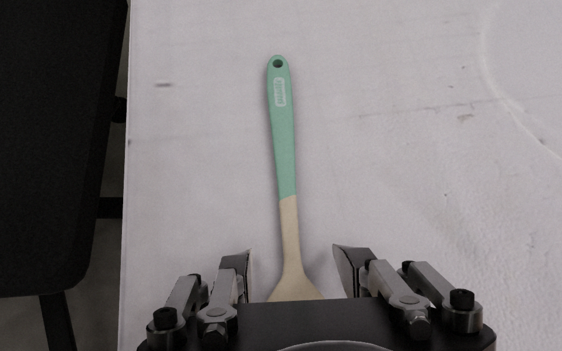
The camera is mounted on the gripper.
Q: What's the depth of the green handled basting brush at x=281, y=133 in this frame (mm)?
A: About 270 mm
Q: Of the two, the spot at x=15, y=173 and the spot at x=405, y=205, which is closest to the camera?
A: The spot at x=405, y=205
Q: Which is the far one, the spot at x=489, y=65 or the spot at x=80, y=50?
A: The spot at x=80, y=50
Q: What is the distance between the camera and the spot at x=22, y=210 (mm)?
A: About 481 mm
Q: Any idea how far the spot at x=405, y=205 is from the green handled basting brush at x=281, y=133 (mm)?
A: About 82 mm
